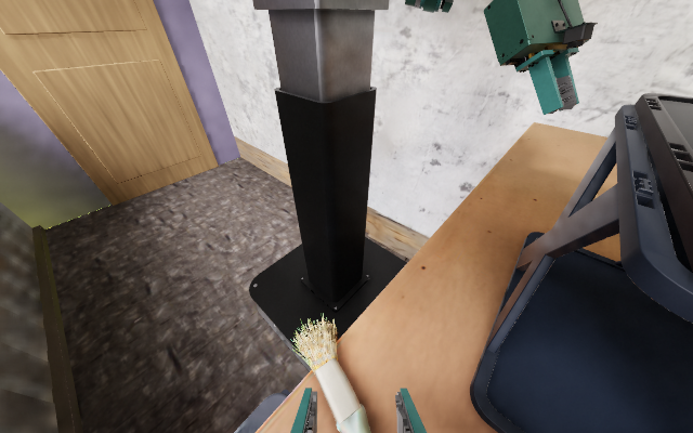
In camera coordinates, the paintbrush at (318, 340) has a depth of 8 inches.
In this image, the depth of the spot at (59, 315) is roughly 43 inches.
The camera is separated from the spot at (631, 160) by 5 inches.
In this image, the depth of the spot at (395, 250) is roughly 55 inches.
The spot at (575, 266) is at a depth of 11 inches.
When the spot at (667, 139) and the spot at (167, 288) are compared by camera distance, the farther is the spot at (167, 288).
